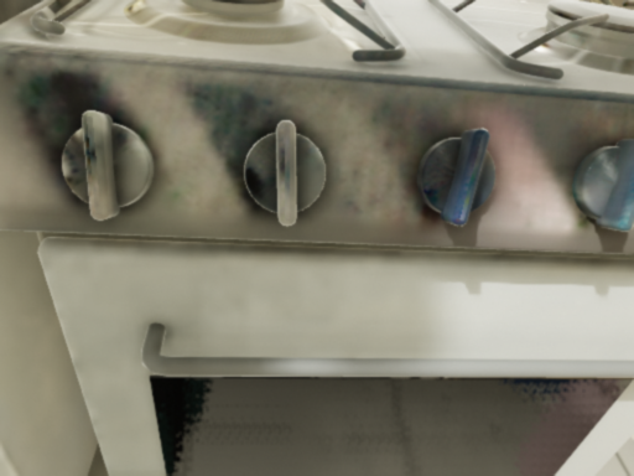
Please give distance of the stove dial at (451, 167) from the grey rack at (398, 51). The distance of the stove dial at (451, 167) from the grey rack at (398, 51) is about 77 mm.
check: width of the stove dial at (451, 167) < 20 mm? nope
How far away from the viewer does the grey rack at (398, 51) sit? The image puts the grey rack at (398, 51) at a depth of 264 mm.
